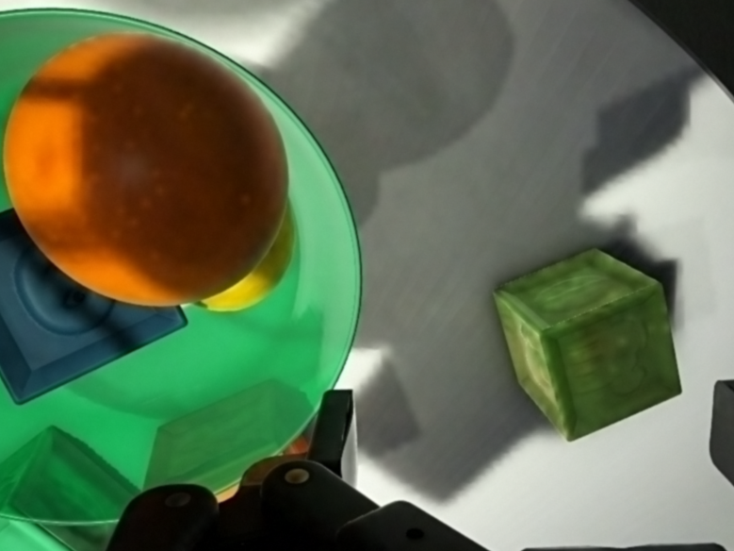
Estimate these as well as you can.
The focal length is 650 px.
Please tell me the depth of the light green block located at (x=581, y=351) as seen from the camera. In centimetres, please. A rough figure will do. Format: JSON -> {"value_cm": 26}
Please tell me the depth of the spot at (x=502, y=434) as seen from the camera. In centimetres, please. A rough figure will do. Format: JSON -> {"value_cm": 33}
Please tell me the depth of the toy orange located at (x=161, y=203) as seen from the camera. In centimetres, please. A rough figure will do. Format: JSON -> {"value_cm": 14}
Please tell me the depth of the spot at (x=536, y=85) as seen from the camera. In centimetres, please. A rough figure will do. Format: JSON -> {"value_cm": 28}
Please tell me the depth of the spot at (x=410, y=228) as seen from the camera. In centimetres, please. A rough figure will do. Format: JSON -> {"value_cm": 29}
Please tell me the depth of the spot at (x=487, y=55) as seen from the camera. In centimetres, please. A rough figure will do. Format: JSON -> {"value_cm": 27}
